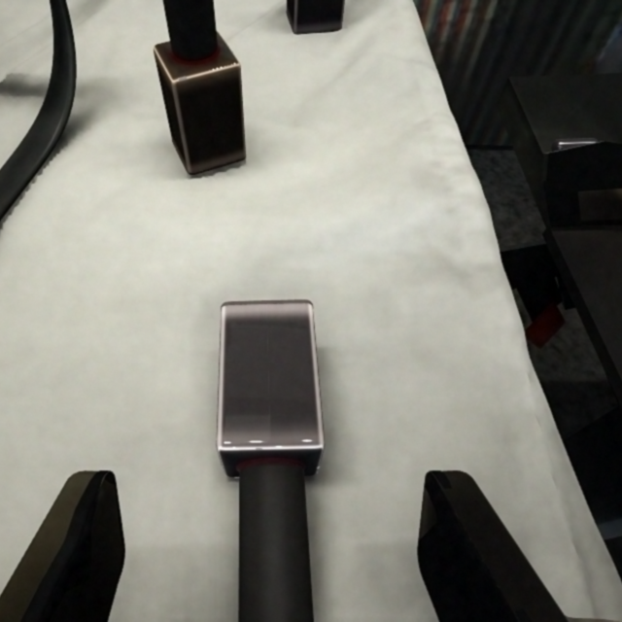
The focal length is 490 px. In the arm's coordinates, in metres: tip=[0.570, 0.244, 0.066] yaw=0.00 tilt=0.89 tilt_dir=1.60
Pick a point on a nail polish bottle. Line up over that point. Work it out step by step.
Nail polish bottle: at (272, 426)
Going straight down, the gripper lands at: (270, 522)
Gap right in the image ~ 0.001 m
Gap up in the image ~ 0.021 m
Image right, in the arm's axes = (cos(yaw), sin(yaw)) = (cos(0.00), sin(0.00)) = (1.000, 0.000)
Image up, in the arm's axes = (-sin(yaw), cos(yaw)) = (0.000, 1.000)
Move = gap right * image right + gap up * image up = 0.001 * (1.000, 0.000) + 0.021 * (0.000, 1.000) = (0.001, 0.021) m
New position = tip + move = (0.570, 0.244) + (0.001, 0.021) = (0.571, 0.265) m
Length of the move = sqrt(0.001**2 + 0.021**2) = 0.021 m
Lined up before moving (within 0.02 m)? 0.021 >= 0.02, so no
